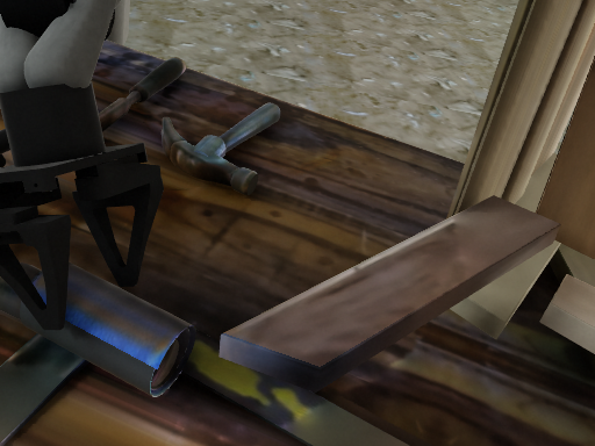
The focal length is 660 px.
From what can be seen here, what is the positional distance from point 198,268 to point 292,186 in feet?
0.573

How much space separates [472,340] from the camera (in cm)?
55.9

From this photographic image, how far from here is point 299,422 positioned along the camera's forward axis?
44.8cm

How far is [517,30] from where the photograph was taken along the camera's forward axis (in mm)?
431

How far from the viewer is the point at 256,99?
0.845m

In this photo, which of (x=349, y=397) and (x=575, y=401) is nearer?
(x=349, y=397)

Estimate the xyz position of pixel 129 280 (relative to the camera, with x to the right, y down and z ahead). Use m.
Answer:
(-0.122, 0.042, 0.479)

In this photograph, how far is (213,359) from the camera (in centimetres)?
47.7

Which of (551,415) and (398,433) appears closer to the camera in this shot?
(398,433)

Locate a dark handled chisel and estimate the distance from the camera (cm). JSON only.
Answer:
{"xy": [148, 85], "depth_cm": 76.7}

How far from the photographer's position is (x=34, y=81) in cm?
39.3

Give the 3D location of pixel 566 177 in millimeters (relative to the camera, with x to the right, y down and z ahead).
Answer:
(215, -37, 526)

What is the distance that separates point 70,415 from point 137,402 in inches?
1.70

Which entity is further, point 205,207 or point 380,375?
point 205,207

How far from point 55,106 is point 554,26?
35.8 cm

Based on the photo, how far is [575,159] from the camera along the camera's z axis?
515mm

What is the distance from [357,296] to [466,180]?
0.493 feet

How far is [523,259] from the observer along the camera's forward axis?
48.1 cm
